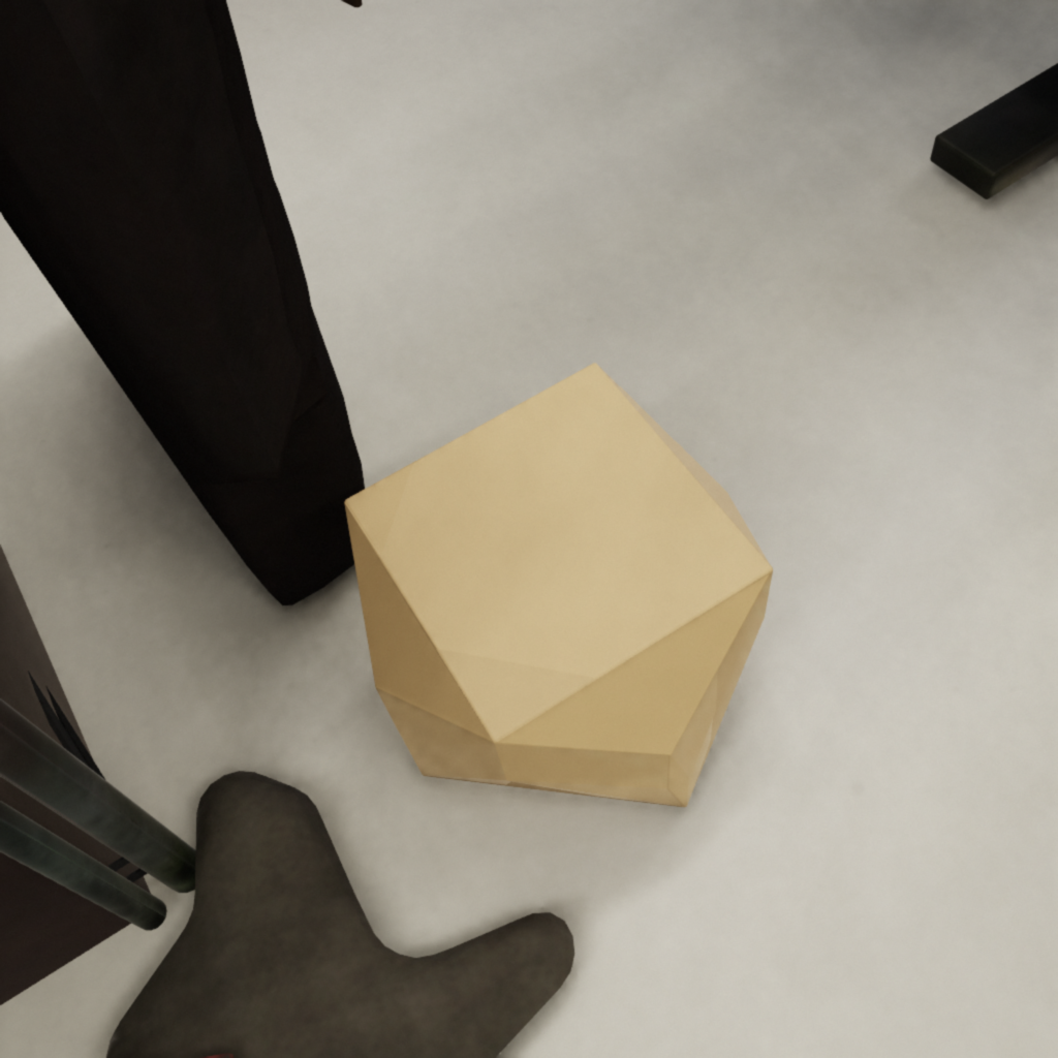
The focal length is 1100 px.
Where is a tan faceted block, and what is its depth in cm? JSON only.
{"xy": [618, 596], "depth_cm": 59.0}
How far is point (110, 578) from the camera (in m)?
0.84
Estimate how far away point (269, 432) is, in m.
0.51
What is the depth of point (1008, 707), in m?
0.72
